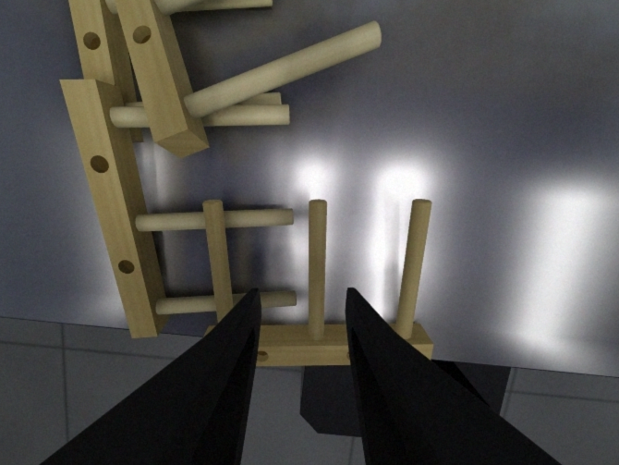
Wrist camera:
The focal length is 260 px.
**I need to know if the spot at pixel x=600, y=344 is closer than 13 centimetres to the camera. Reply YES or NO.**
NO.

**Calculate the distance from the spot at pixel x=600, y=344 to the spot at pixel x=112, y=232. [centimetres]**
~30.5 centimetres.

**Could you estimate how far the spot at pixel x=112, y=232 is from the camera (centimetres)?**
~13.1 centimetres.

**Which is closest to the camera between the spot at pixel x=281, y=9 and the spot at pixel x=504, y=457?**
The spot at pixel x=504, y=457.

**Please tell me the depth of the spot at pixel x=515, y=192 as seen from the camera. [centimetres]**
~15.8 centimetres.

